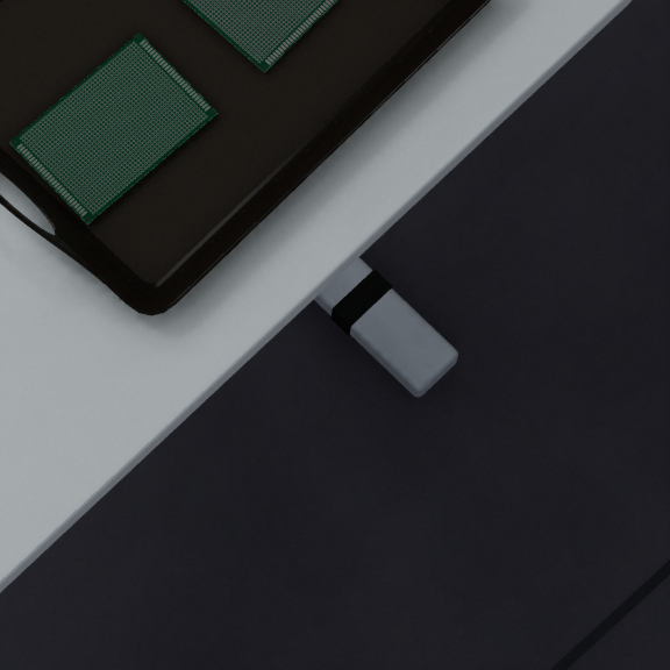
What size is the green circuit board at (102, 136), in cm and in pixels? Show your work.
Physical span: about 12.0 cm
Endpoints: (48, 183), (177, 73)
Apparent span = sqrt((177 - 48)^2 + (183 - 73)^2) = 170 px
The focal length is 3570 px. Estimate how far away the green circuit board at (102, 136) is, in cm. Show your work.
Depth = focal length * physical span / apparent span = 3570 * 12.0 / 170 = 252.0 cm
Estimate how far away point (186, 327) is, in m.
2.414
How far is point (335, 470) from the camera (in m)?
3.271
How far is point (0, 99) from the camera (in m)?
2.462
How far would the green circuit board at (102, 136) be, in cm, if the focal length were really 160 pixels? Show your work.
Depth = focal length * physical span / apparent span = 160 * 12.0 / 170 = 11.3 cm
